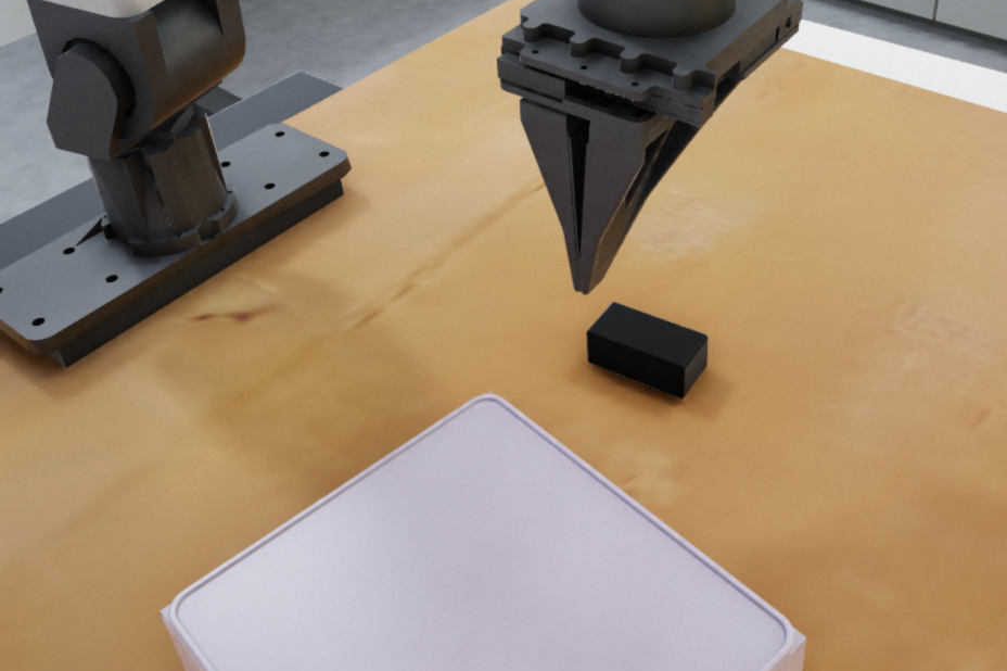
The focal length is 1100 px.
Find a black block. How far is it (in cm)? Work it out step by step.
Pixel: (663, 359)
Edge pixels: (591, 326), (703, 370)
Span in the image = √((703 - 591)² + (370 - 326)²) = 120 px
Physical span ≈ 5.4 cm
Depth = focal length × physical span / span in the image = 1100 × 5.4 / 120 = 49.5 cm
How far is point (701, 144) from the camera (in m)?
0.67
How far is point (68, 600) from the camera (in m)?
0.42
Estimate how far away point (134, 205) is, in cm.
54.7
